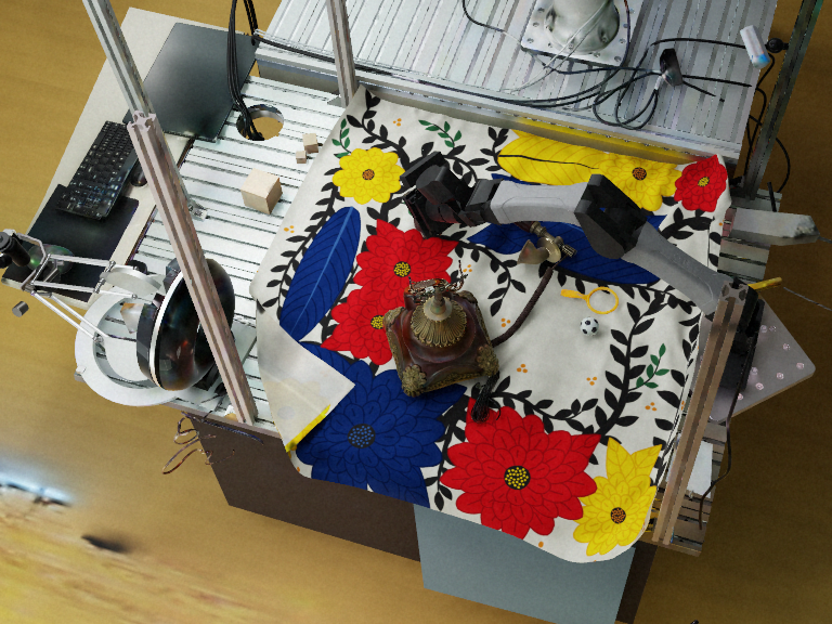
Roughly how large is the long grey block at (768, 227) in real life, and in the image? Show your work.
Physical size ≈ 17.3 cm
Endpoints: (731, 223), (820, 233)
Apparent size = √((820 − 731)² + (233 − 223)²) = 90 px
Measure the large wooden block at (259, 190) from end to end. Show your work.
Physical size ≈ 8.7 cm
Endpoints: (242, 184), (280, 198)
Apparent size = √((280 − 242)² + (198 − 184)²) = 40 px
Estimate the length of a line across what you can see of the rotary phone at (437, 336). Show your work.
Physical size ≈ 20.0 cm
Endpoints: (420, 281), (453, 383)
Apparent size = √((453 − 420)² + (383 − 281)²) = 107 px
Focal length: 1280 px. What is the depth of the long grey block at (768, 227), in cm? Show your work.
Distance = focal length × physical size ÷ apparent size = 1280 × 17.3 ÷ 90 = 246.0 cm
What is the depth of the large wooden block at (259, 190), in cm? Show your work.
Distance = focal length × physical size ÷ apparent size = 1280 × 8.7 ÷ 40 = 278.4 cm
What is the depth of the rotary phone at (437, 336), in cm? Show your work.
Distance = focal length × physical size ÷ apparent size = 1280 × 20.0 ÷ 107 = 239.3 cm
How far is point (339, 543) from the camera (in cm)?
304.1
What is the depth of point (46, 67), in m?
3.86
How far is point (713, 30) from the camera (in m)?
2.72
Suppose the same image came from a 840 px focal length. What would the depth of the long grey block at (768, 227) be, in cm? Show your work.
Distance = focal length × physical size ÷ apparent size = 840 × 17.3 ÷ 90 = 161.5 cm
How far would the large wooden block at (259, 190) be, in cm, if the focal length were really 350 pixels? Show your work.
Distance = focal length × physical size ÷ apparent size = 350 × 8.7 ÷ 40 = 76.1 cm
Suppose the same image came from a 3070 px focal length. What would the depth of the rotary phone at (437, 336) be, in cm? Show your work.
Distance = focal length × physical size ÷ apparent size = 3070 × 20.0 ÷ 107 = 573.8 cm
